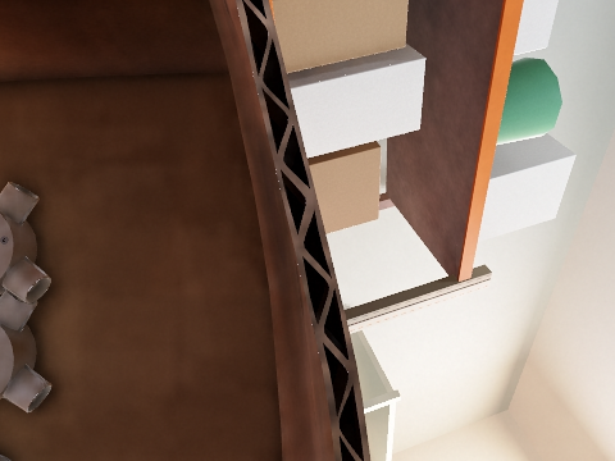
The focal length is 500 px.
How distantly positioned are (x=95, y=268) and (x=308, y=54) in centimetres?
63.8

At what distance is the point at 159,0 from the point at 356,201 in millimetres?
877

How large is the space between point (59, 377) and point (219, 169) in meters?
0.188

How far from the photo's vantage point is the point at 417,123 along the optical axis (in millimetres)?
1032

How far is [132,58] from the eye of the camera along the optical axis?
1.150ft

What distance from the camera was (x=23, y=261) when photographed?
0.340 m

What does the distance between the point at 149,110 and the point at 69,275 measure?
135mm

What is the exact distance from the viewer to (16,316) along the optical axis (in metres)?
0.336

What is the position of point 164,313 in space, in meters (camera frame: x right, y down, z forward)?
(-0.103, 0.060, 0.365)

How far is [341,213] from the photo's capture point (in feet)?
3.744

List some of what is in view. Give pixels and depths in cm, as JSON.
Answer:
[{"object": "junction box", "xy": [4, 359], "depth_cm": 32.7}]

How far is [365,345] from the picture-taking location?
2005 mm

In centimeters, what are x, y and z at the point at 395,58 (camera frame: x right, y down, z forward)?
(16.6, -32.4, 94.9)

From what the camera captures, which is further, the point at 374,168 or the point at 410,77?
the point at 374,168

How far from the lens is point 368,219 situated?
118.3cm

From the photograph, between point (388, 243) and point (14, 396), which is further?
point (388, 243)

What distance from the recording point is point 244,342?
14.35 inches

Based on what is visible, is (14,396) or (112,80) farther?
(112,80)
